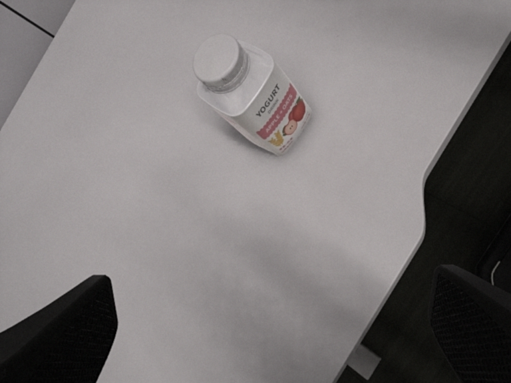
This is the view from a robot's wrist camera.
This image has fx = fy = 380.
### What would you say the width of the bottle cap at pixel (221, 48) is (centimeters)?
3.8 cm

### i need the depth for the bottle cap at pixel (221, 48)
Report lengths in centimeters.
27.5 cm

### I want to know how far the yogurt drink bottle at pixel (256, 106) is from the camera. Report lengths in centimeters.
29.5 cm

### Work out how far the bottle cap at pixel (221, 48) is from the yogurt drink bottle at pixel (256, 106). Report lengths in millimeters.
49 mm

